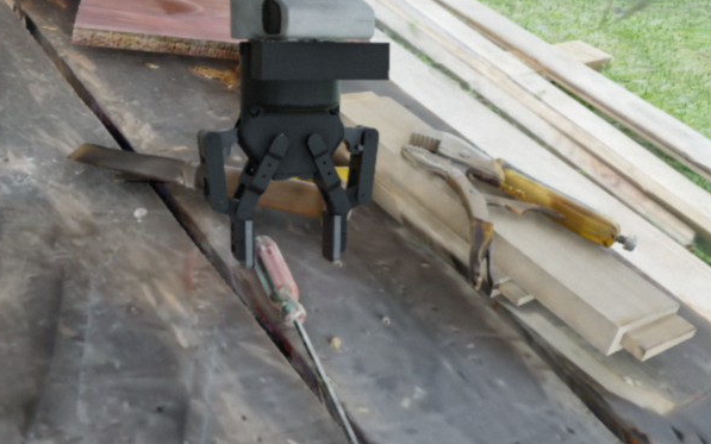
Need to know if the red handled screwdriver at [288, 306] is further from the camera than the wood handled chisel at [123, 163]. no
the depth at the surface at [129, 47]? around 100.2cm
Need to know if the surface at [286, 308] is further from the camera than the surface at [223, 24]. no
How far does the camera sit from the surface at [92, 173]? around 80.2cm
